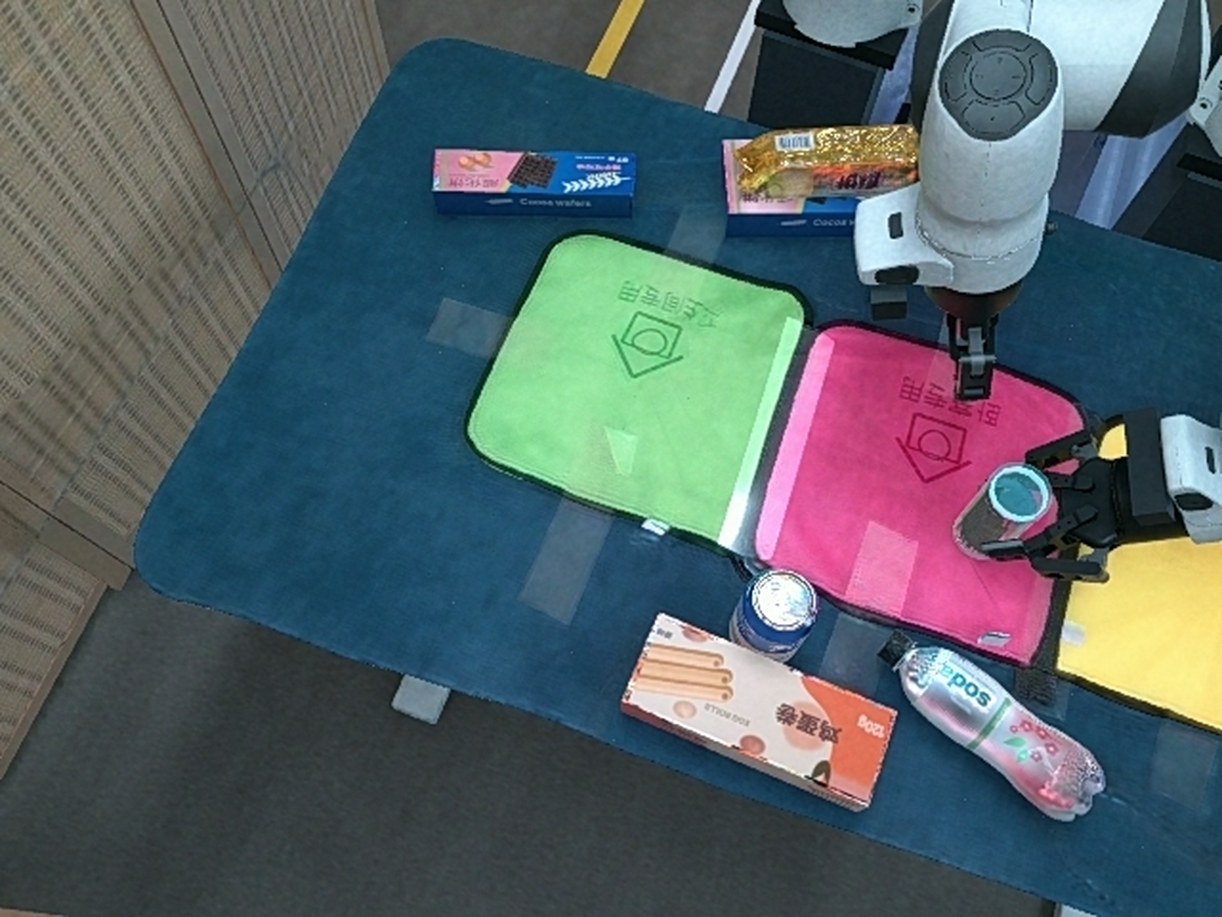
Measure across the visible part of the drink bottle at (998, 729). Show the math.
Actual span ≈ 5.5 cm
Opposite edges: (979, 754), (1018, 703)
Apparent span = √((1018 − 979)² + (754 − 703)²) = 64 px
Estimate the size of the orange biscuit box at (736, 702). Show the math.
Actual span ≈ 22.0 cm
Opposite edges: (637, 661), (881, 763)
Apparent span = √((881 − 637)² + (763 − 661)²) = 264 px
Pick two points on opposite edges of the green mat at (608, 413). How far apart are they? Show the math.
Actual span ≈ 31.3 cm
Opposite edges: (481, 458), (774, 356)
Apparent span = √((774 − 481)² + (458 − 356)²) = 310 px
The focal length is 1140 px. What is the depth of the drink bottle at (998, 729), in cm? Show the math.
Distance from the camera = focal length × actual span / apparent span = 1140 × 5.5 / 64 = 98.0 cm
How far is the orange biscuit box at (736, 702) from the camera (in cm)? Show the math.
Distance from the camera = focal length × actual span / apparent span = 1140 × 22.0 / 264 = 95.0 cm
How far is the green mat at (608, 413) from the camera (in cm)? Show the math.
Distance from the camera = focal length × actual span / apparent span = 1140 × 31.3 / 310 = 115.1 cm
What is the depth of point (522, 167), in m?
1.198
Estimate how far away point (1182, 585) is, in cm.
106.9
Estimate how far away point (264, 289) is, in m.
1.786
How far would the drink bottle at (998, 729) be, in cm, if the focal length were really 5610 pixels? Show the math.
Distance from the camera = focal length × actual span / apparent span = 5610 × 5.5 / 64 = 482.1 cm
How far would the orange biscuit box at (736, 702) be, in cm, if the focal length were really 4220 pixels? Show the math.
Distance from the camera = focal length × actual span / apparent span = 4220 × 22.0 / 264 = 351.7 cm
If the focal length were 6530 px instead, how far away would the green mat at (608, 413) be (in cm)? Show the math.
Distance from the camera = focal length × actual span / apparent span = 6530 × 31.3 / 310 = 659.3 cm
